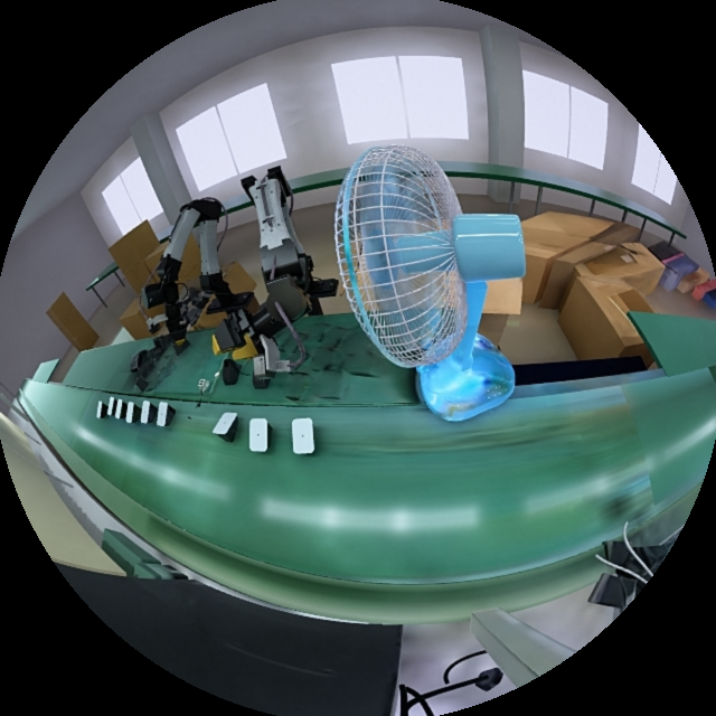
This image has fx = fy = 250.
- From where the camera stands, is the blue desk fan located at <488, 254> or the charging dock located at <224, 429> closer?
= blue desk fan
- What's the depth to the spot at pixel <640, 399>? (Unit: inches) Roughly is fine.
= 14
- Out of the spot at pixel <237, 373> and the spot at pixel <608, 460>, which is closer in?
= spot at pixel <608, 460>
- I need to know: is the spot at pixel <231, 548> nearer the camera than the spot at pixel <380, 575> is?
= No.
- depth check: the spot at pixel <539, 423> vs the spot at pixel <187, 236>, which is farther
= spot at pixel <187, 236>
